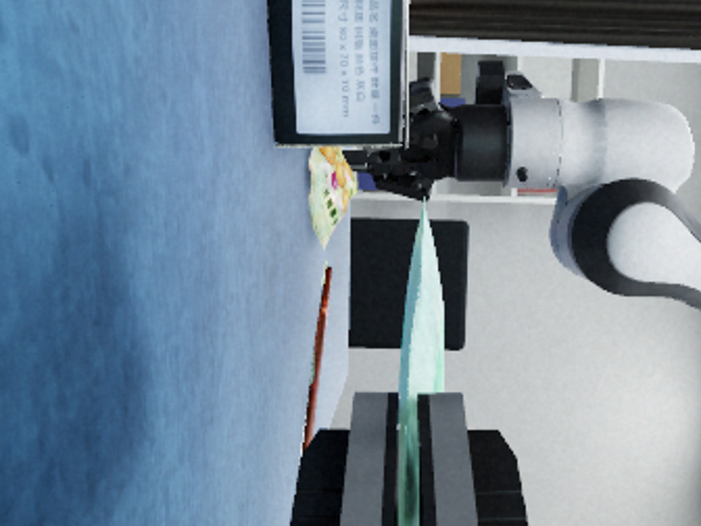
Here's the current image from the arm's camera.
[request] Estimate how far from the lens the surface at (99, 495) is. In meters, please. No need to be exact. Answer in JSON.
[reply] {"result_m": 0.21}
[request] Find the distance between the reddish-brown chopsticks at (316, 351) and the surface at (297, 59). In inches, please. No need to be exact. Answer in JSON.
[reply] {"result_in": 12}
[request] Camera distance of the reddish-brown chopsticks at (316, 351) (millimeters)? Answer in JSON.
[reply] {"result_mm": 659}
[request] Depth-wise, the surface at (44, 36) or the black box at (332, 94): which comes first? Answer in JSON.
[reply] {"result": "surface at (44, 36)"}
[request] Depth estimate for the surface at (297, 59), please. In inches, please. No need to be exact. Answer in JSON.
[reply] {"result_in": 17}
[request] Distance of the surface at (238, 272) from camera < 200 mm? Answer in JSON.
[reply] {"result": false}
